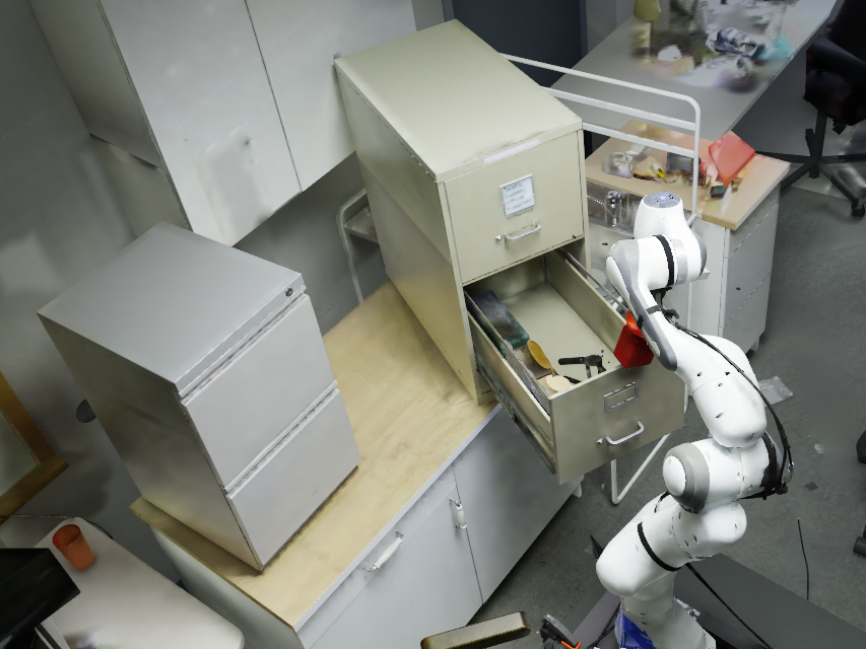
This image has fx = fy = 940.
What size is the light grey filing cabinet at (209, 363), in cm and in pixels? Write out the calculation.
Real span: about 80.7 cm
Opposite edges: (136, 239), (304, 526)
Apparent span = sqrt((304 - 136)^2 + (526 - 239)^2) = 333 px
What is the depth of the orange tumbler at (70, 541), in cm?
262.4
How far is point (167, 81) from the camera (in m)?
2.24
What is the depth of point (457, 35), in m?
2.62
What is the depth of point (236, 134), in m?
2.46
